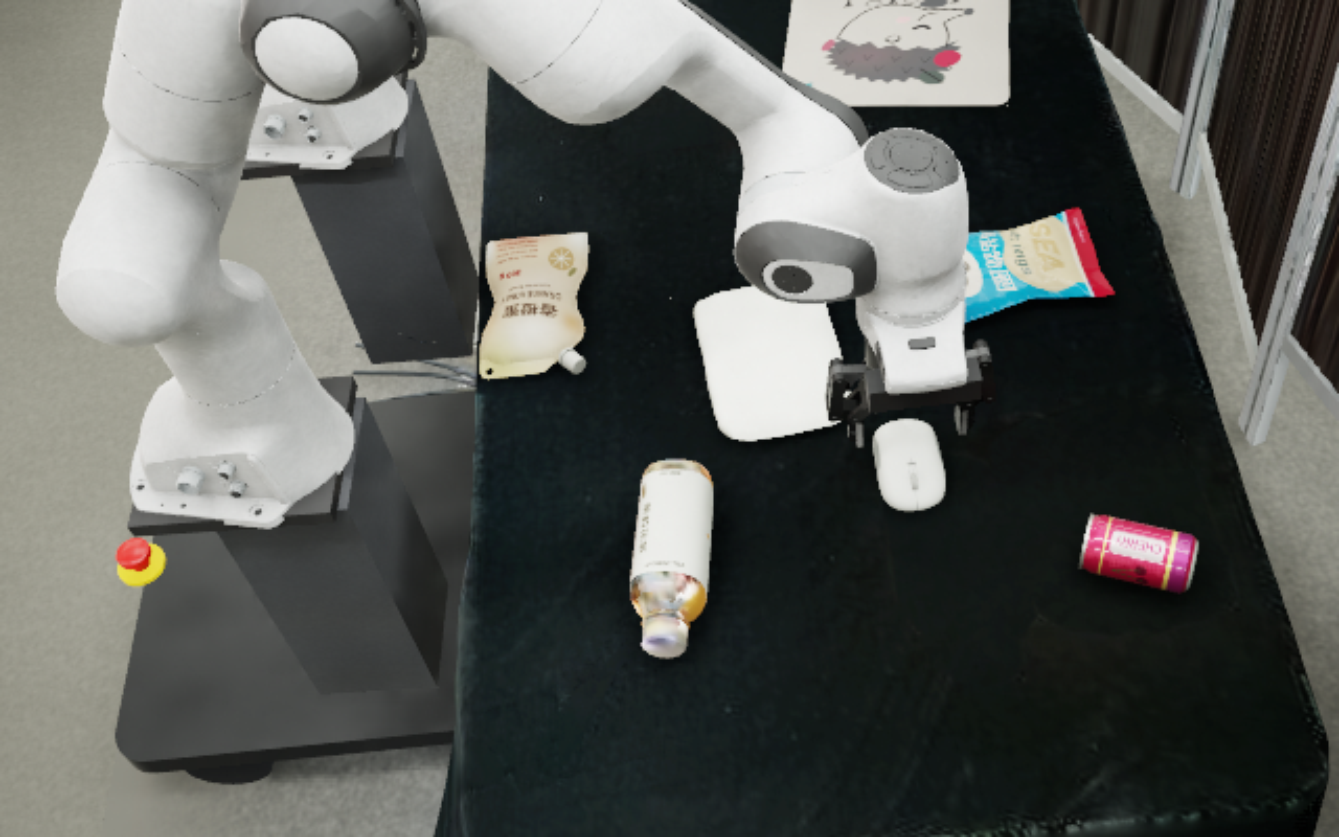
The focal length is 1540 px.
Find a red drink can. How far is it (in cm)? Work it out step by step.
Pixel: (1135, 561)
Edges: (1083, 540), (1194, 566)
Apparent span = sqrt((1194 - 1083)**2 + (566 - 540)**2) = 114 px
True span ~ 9.2 cm
Depth = focal length * true span / apparent span = 1540 * 9.2 / 114 = 124.3 cm
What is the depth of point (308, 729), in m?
1.996
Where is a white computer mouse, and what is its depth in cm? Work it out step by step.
Pixel: (919, 455)
Edges: (876, 470), (941, 460)
Apparent span = sqrt((941 - 876)**2 + (470 - 460)**2) = 66 px
True span ~ 5.9 cm
Depth = focal length * true span / apparent span = 1540 * 5.9 / 66 = 137.7 cm
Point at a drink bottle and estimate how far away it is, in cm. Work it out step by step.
Pixel: (672, 501)
Edges: (634, 541), (710, 546)
Apparent span = sqrt((710 - 634)**2 + (546 - 541)**2) = 76 px
True span ~ 6.8 cm
Depth = focal length * true span / apparent span = 1540 * 6.8 / 76 = 137.8 cm
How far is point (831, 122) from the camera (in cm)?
122.4
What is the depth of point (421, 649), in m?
1.728
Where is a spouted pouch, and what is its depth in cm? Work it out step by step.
Pixel: (513, 335)
Edges: (493, 303), (576, 308)
Apparent span = sqrt((576 - 493)**2 + (308 - 303)**2) = 83 px
True span ~ 9.0 cm
Depth = focal length * true span / apparent span = 1540 * 9.0 / 83 = 167.0 cm
